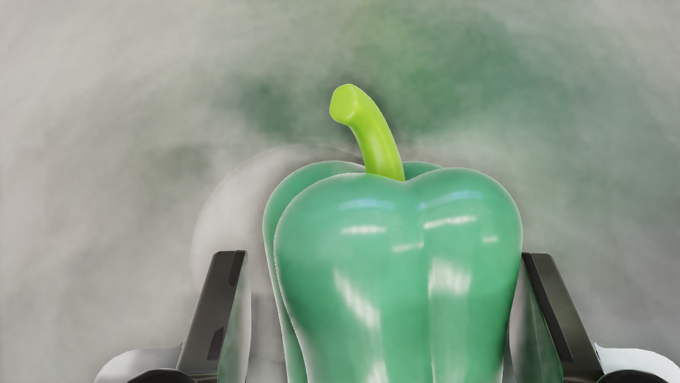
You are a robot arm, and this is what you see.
claw tip to point (482,135) distance	38mm
finger alignment to point (332,155)	left 10mm, then up 19mm
end effector approach offset of point (329,84)	21mm
axial distance tip to point (332,155)	23mm
fingertip line-up move for point (329,84)	left 10mm, then up 35mm
